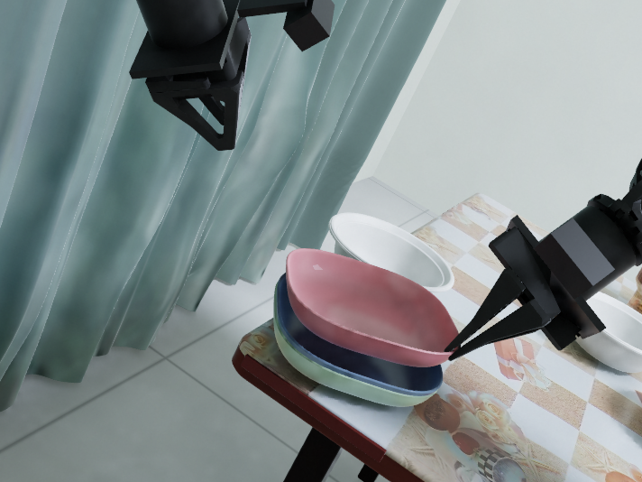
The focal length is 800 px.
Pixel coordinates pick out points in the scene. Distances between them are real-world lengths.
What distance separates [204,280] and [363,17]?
0.614 metres

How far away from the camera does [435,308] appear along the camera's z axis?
0.684 meters

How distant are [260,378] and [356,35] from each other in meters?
1.144

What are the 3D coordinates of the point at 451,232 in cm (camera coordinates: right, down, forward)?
(17.5, -1.1, 106.7)

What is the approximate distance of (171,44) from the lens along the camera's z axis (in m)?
0.562

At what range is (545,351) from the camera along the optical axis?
85.3 cm

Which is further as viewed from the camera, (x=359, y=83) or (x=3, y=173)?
(x=359, y=83)

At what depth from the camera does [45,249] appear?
0.961 meters

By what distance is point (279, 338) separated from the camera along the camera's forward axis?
60.3 centimetres

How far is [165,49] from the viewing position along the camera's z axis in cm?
56.7

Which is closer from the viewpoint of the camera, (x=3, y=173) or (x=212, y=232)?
(x=3, y=173)

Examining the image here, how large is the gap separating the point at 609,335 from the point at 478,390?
21.8 cm

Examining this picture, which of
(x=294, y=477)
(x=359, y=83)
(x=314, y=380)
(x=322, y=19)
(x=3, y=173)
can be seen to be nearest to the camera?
(x=322, y=19)

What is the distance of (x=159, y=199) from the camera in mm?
1165

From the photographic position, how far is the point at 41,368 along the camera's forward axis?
128.1 cm

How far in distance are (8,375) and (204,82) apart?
747 millimetres

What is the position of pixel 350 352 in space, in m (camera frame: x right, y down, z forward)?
(0.024, 0.091, 0.656)
